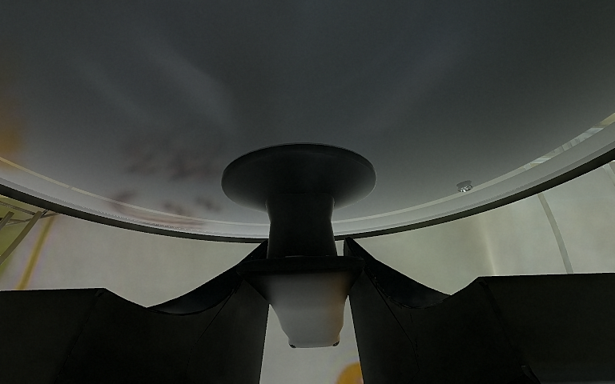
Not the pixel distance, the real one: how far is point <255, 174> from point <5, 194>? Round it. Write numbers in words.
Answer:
Fourteen centimetres
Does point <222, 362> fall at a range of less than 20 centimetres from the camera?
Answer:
Yes
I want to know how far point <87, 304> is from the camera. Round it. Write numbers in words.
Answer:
Three centimetres
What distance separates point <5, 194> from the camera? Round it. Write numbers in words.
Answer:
Sixteen centimetres
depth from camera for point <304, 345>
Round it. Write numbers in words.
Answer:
Twenty centimetres
